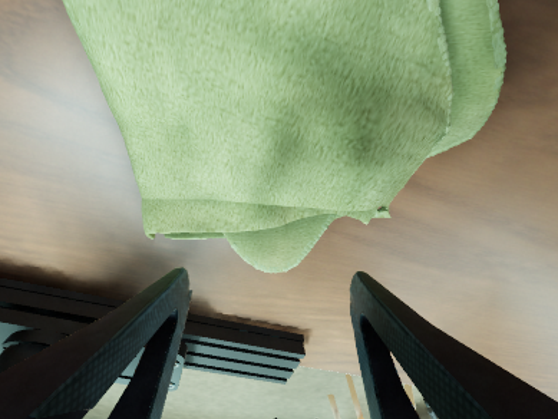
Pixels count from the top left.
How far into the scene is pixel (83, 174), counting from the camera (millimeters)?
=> Roughly 150 mm.
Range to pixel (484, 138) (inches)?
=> Estimated at 5.7 in.
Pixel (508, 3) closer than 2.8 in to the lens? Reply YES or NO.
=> NO
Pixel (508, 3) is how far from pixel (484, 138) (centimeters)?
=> Roughly 6.0 cm.
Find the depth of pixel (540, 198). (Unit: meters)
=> Close to 0.167 m.
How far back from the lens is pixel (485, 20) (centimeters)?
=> 9.2 cm from the camera.
